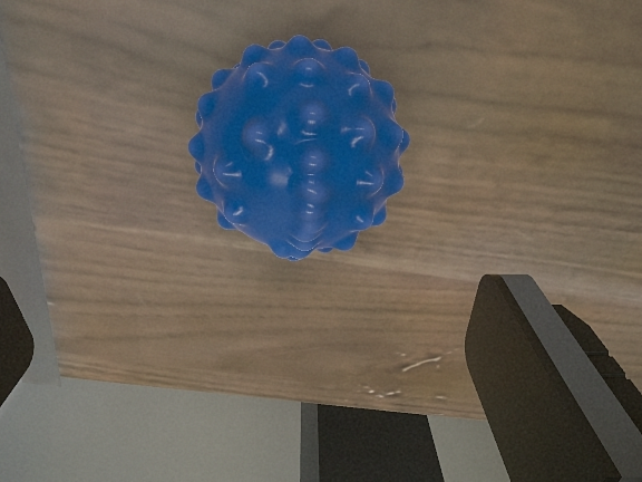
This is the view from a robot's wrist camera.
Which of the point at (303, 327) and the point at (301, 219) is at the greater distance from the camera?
the point at (303, 327)
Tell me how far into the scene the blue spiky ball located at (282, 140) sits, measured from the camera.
approx. 3.8 in
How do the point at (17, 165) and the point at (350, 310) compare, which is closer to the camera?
the point at (17, 165)
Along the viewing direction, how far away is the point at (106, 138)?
approx. 6.1 in
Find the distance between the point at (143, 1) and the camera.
approx. 5.2 in
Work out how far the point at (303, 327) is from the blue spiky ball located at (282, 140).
approx. 5.0 in
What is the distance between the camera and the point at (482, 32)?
approx. 5.5 in
